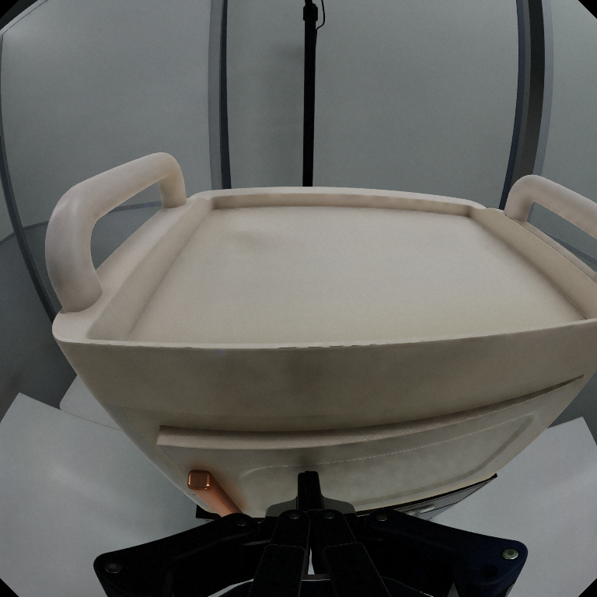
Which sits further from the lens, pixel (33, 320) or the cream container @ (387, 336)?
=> pixel (33, 320)
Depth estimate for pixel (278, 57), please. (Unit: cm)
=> 57.3
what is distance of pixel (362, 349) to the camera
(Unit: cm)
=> 8.3
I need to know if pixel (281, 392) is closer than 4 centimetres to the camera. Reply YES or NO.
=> NO.
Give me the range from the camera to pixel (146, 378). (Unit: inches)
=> 3.5
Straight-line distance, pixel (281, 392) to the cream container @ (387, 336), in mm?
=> 58
